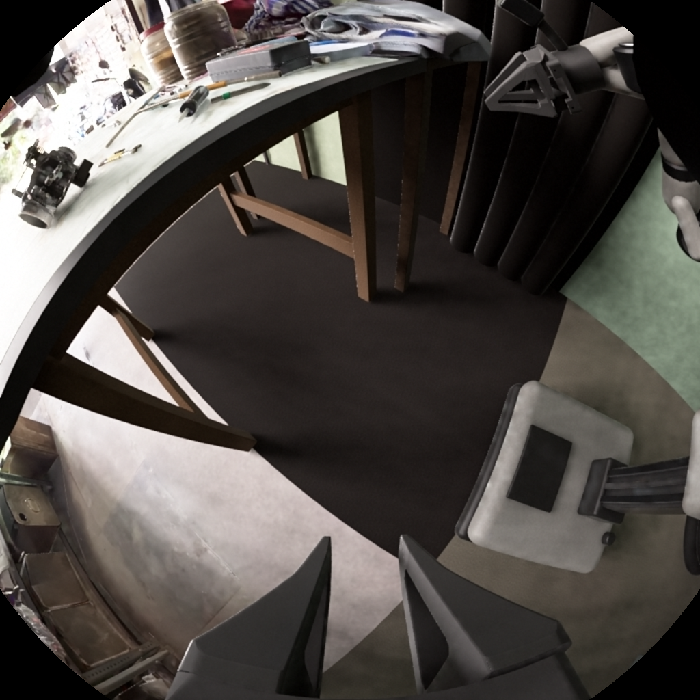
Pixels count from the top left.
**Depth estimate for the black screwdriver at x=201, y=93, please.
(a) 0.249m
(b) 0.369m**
(a) 0.249m

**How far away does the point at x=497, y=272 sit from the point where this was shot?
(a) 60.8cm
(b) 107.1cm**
(b) 107.1cm

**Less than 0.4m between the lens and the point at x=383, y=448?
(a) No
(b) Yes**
(a) No

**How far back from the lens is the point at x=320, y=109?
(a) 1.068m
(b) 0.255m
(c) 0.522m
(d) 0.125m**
(b) 0.255m

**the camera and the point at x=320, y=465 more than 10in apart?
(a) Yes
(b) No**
(a) Yes

